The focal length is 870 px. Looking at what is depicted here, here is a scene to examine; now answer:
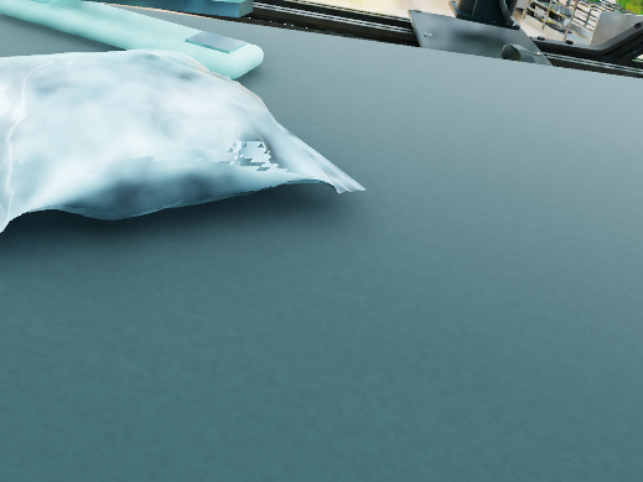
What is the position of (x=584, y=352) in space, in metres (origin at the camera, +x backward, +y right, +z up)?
(-0.265, 0.074, -0.032)

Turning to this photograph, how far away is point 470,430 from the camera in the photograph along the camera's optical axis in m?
0.221

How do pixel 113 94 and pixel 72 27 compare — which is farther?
pixel 72 27

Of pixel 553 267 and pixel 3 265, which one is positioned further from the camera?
pixel 553 267

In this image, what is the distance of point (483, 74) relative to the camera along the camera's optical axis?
511 mm

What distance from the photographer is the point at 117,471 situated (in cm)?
18.1

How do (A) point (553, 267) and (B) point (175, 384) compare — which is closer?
(B) point (175, 384)

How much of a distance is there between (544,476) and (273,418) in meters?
0.063

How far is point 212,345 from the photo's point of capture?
0.227 m

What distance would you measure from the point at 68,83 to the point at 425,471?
0.522 feet

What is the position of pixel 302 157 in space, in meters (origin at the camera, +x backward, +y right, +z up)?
(-0.296, -0.006, 0.028)

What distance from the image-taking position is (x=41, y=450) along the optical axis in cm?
18.1

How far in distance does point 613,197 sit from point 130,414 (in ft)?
0.823

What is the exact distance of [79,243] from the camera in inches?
10.09

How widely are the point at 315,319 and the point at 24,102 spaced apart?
11.2 centimetres

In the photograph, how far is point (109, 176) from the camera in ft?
0.811

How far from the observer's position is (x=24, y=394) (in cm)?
19.4
